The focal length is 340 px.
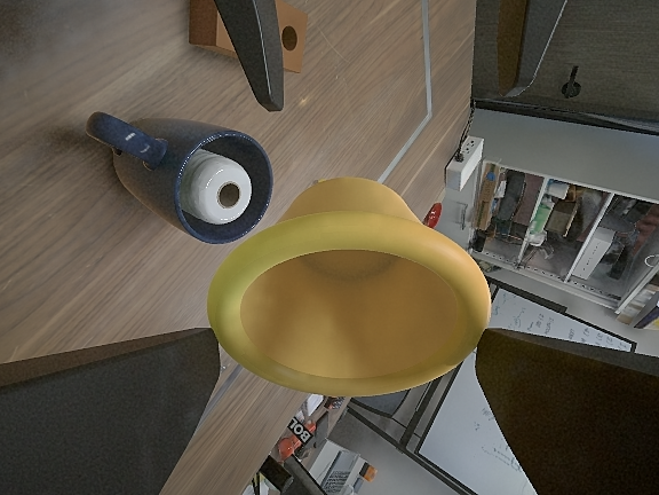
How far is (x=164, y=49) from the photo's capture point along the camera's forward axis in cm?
28.2

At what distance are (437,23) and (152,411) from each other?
2.382 feet

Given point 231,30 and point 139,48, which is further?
point 139,48

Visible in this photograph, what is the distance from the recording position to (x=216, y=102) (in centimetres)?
33.2

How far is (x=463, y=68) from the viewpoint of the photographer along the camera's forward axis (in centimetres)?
75.3

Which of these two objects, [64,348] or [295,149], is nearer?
[64,348]

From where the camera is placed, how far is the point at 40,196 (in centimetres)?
25.6

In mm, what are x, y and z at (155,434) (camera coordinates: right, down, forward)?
(-24, 26, 49)

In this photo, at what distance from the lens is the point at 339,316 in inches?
3.62

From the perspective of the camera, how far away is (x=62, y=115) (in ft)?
0.815

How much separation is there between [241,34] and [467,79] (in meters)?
0.872

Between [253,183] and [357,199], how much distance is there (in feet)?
0.791

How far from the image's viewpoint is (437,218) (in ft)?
5.602

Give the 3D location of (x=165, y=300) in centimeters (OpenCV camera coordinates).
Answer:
(-17.0, 5.6, 36.6)

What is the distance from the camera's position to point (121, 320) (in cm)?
33.7

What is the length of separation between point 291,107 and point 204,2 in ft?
0.477

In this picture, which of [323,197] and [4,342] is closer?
[323,197]
